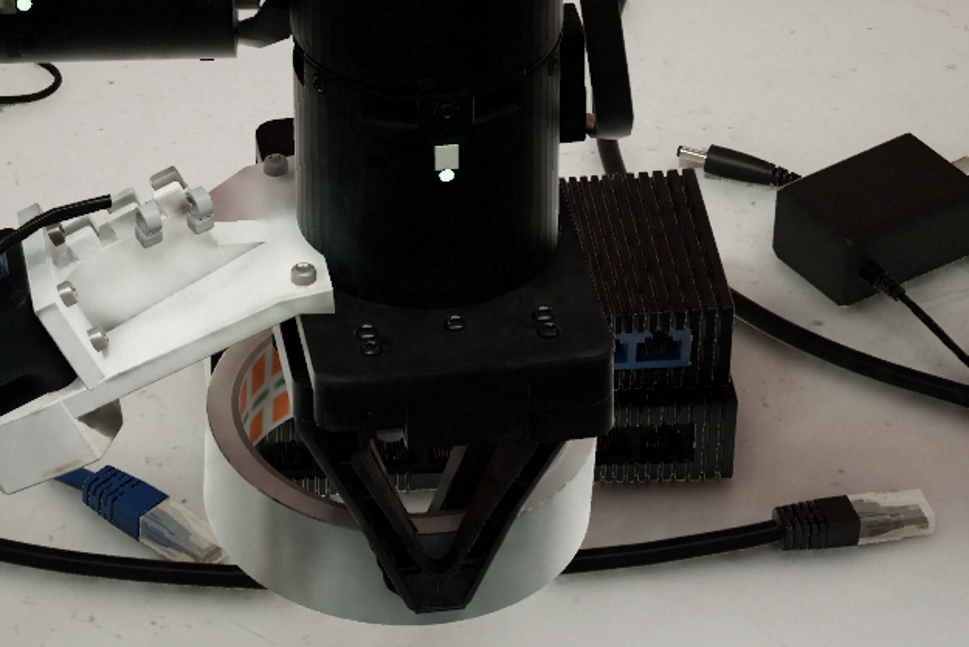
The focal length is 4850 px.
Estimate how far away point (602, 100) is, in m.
1.015
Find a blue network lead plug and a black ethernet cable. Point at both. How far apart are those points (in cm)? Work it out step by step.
Blue network lead plug: at (137, 500), depth ≈ 128.8 cm
Black ethernet cable: at (228, 573), depth ≈ 127.1 cm
Offset in the image plane ≈ 3.1 cm
Depth offset = 128.8 - 127.1 = 1.7 cm
Total distance = sqrt(offset in the image plane^2 + depth offset^2) = sqrt(3.1^2 + 1.7^2) = 3.5 cm
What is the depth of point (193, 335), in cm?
103.7
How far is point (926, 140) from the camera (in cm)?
145.0
